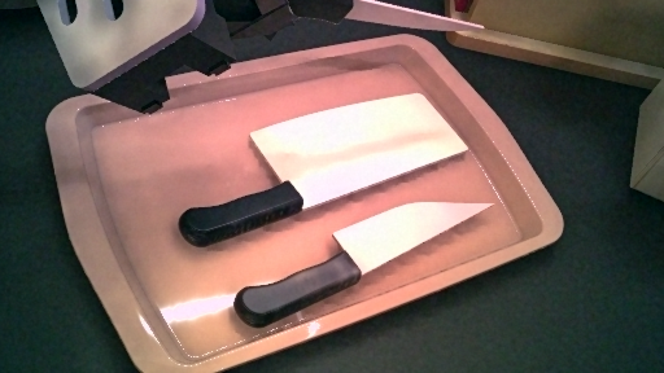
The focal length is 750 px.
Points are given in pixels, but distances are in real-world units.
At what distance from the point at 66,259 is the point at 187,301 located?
5.3 cm

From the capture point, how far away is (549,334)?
34.2 centimetres

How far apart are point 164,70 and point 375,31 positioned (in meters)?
0.263

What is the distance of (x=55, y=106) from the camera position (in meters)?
0.358

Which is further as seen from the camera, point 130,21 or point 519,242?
point 519,242

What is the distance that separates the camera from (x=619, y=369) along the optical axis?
1.112 ft

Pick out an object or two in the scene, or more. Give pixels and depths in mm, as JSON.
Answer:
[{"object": "toy kitchen knife", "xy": [375, 235], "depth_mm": 339}, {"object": "cleaver", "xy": [327, 156], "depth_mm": 366}]

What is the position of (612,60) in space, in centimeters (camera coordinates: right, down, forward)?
(17.3, -7.8, 46.2)

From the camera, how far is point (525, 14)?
442mm

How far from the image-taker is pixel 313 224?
0.346m

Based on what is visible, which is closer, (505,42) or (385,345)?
(385,345)

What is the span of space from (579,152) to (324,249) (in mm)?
170

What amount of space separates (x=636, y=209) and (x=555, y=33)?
0.390 feet

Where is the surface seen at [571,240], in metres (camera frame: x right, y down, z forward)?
(0.121, 0.027, 0.379)

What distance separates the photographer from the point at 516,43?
0.450m

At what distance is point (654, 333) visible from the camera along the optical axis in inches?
14.00

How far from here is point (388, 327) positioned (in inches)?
12.82

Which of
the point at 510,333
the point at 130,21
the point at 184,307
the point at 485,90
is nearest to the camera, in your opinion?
the point at 130,21
